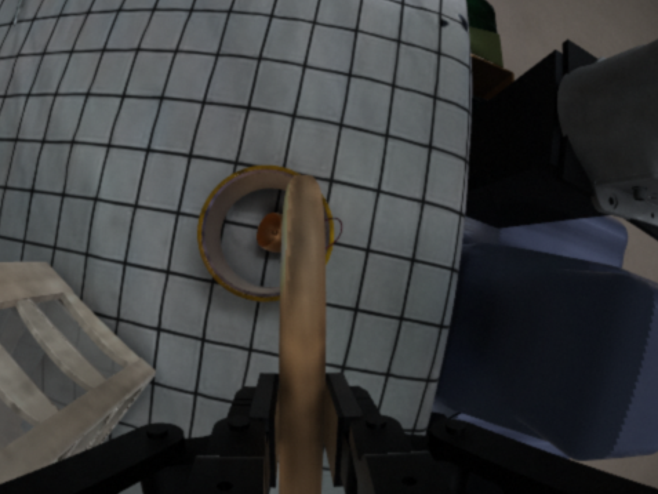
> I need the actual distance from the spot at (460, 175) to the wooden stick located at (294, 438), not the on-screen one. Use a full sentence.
The distance from the spot at (460, 175) to the wooden stick located at (294, 438) is 0.266 metres.
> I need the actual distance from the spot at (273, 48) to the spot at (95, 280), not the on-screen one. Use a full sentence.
The distance from the spot at (273, 48) to the spot at (95, 280) is 0.251 metres.
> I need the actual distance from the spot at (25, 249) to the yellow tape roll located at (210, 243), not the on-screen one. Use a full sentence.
The distance from the spot at (25, 249) to the yellow tape roll located at (210, 243) is 0.197 metres.
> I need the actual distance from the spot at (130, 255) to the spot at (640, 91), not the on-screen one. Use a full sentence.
The distance from the spot at (130, 255) to the spot at (640, 91) is 0.444 metres.
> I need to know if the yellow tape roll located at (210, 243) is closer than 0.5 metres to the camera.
Yep.
